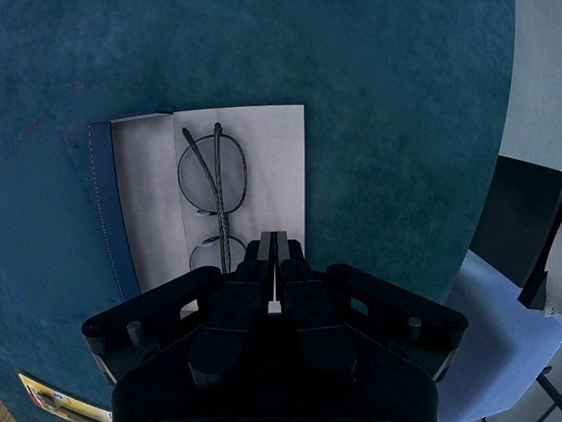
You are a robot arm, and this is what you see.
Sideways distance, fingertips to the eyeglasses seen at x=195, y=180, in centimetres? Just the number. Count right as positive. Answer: -5.1
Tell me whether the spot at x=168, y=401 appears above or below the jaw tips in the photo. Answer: below
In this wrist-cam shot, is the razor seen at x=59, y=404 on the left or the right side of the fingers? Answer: left
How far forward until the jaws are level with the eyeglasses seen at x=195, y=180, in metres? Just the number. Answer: 0.038
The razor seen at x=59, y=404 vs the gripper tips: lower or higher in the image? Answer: lower
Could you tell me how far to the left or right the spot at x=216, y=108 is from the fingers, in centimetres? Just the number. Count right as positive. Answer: -3.6
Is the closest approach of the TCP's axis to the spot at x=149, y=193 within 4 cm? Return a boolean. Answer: false
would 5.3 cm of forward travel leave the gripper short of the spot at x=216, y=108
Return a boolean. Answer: false
